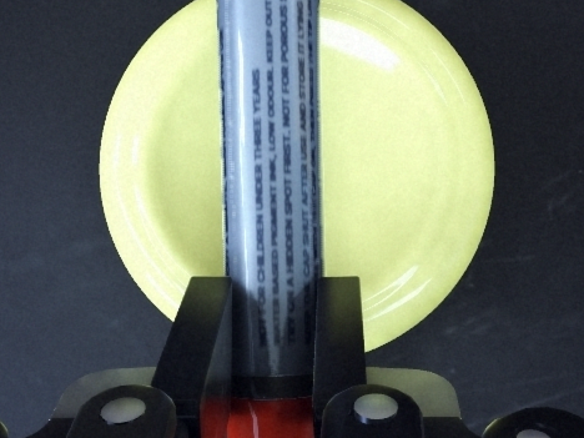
Does point <479, 221> or point <313, 117> sit farther from the camera?
A: point <313, 117> B: point <479, 221>
B
Does point <129, 202> or point <522, 293> sit farther from the camera?
A: point <129, 202> B: point <522, 293>
B
Does point <111, 151> or point <479, 383> sit farther from the camera?
A: point <111, 151> B: point <479, 383>
B
